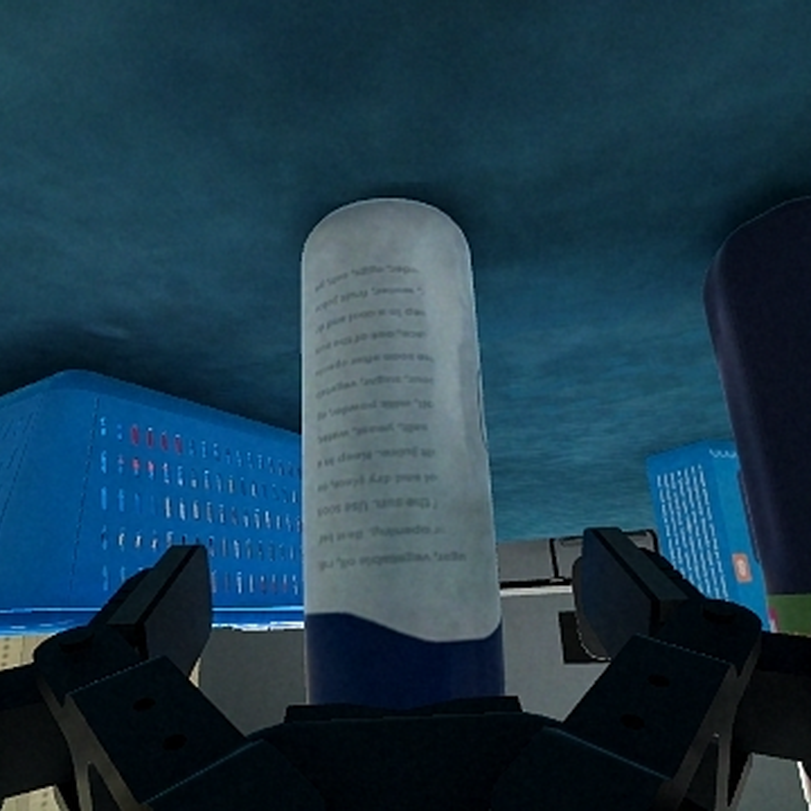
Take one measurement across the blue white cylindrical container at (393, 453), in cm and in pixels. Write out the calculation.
Actual size ~ 4.6 cm
Edges: (302, 458), (486, 448)
Apparent size = sqrt((486 - 302)**2 + (458 - 448)**2) = 184 px
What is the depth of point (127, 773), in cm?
6.5
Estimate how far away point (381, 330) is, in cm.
15.6
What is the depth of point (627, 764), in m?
0.060
